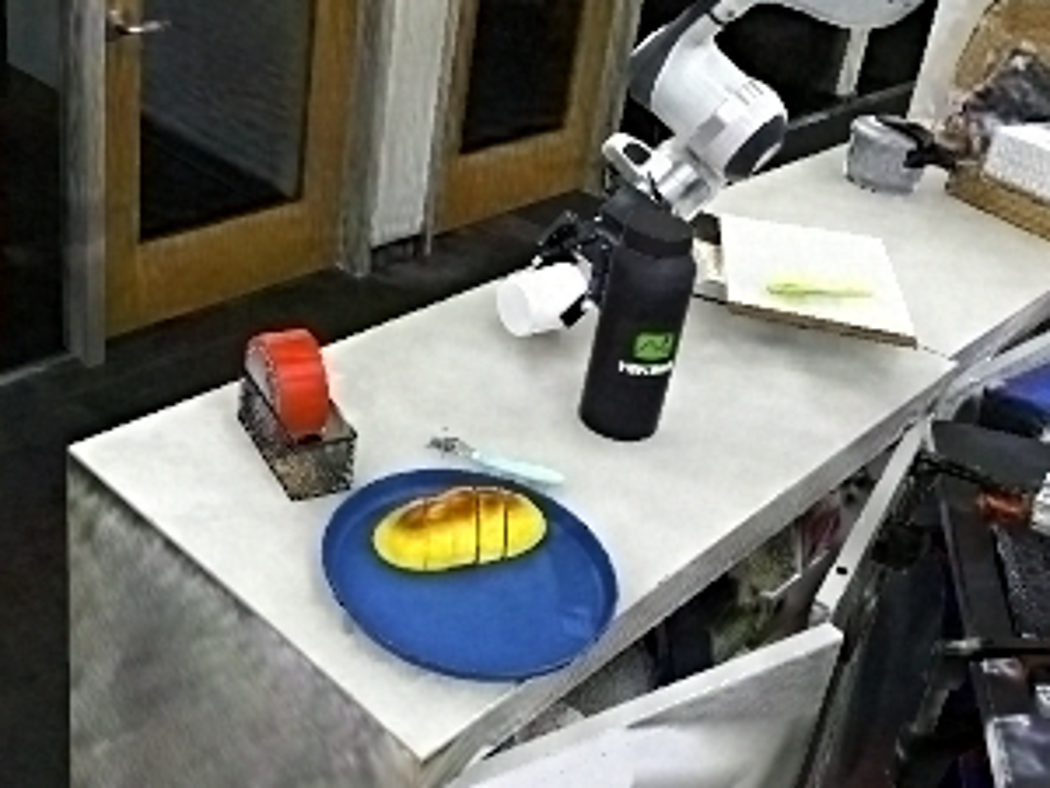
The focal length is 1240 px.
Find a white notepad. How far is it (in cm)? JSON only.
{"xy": [848, 264], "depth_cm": 160.7}
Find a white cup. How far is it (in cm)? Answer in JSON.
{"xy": [519, 309], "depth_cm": 138.6}
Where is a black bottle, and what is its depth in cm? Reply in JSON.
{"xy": [621, 355], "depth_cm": 120.6}
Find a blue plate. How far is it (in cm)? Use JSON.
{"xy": [467, 639], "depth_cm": 96.6}
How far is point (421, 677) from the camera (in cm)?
92.9
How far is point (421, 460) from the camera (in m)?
1.18
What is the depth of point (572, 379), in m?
1.35
